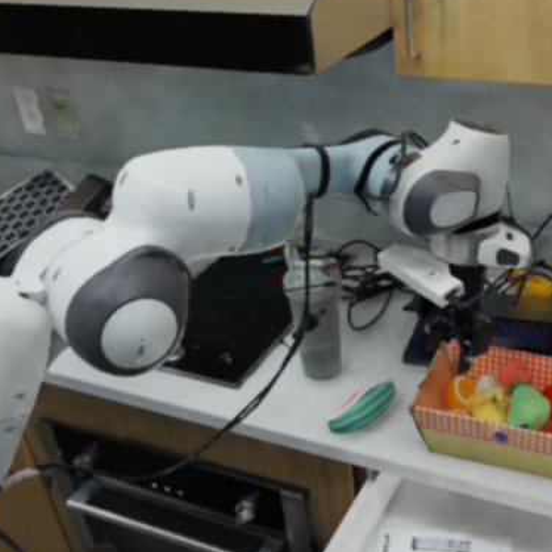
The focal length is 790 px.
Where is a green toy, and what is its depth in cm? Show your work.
Location: (523, 407)
Endpoints: (509, 403), (550, 412)
Apparent size = √((550 - 509)² + (412 - 403)²) = 42 px
Actual size ≈ 6.0 cm
Distance = focal length · actual size / apparent size = 790 · 6.0 / 42 = 112.9 cm
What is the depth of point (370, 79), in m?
1.570
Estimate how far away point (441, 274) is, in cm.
98.6
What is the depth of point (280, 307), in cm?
156.1
